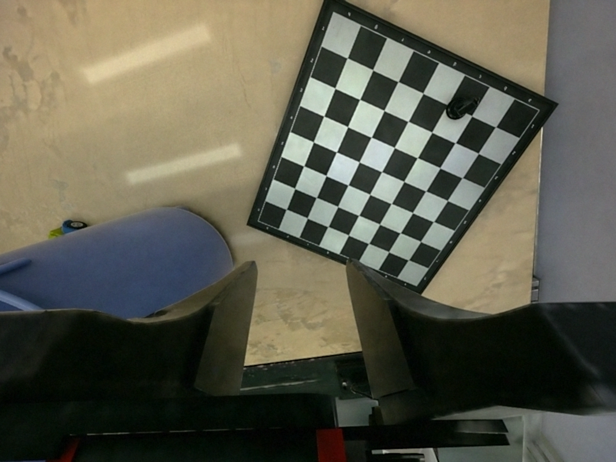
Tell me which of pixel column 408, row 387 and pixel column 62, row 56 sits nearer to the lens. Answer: pixel column 408, row 387
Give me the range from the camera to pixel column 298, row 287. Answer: about 45.9 cm
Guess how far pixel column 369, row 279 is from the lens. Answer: about 10.8 cm
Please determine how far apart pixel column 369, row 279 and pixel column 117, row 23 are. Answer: about 46.9 cm
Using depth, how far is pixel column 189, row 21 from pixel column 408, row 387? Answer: about 44.9 cm
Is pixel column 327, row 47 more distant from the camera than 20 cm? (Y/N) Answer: Y
